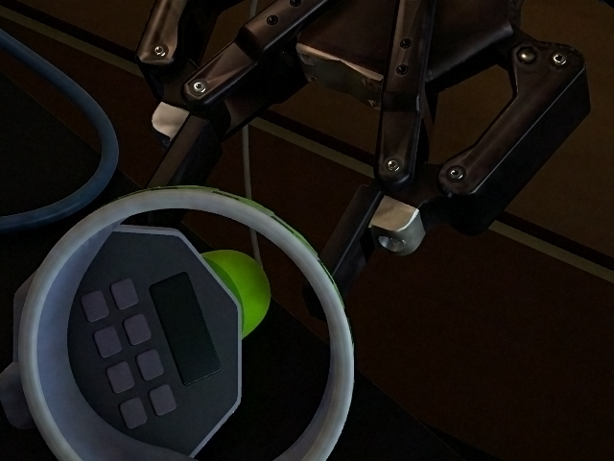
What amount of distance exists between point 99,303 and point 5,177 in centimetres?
13.3

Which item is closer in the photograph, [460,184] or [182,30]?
[460,184]

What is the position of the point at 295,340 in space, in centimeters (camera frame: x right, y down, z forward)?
(-0.4, 3.3, 64.5)

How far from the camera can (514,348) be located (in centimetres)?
142.7

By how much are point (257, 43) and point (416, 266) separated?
80.4 centimetres

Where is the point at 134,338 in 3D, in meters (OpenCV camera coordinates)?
(-0.047, 0.030, 0.586)

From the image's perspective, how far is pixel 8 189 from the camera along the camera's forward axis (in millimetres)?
697

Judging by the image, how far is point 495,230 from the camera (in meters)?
1.382

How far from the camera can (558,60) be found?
631 millimetres

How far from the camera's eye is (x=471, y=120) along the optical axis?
1.347m

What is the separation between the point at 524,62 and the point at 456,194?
0.047m

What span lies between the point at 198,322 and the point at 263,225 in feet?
0.259

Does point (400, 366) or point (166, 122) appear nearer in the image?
point (166, 122)

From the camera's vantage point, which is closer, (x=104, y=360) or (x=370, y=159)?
(x=104, y=360)

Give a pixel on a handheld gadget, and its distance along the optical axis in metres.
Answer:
[139, 323], 0.587 metres

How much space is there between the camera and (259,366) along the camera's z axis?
0.635 m

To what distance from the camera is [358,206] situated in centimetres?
62.3

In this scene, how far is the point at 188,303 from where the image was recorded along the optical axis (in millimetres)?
596
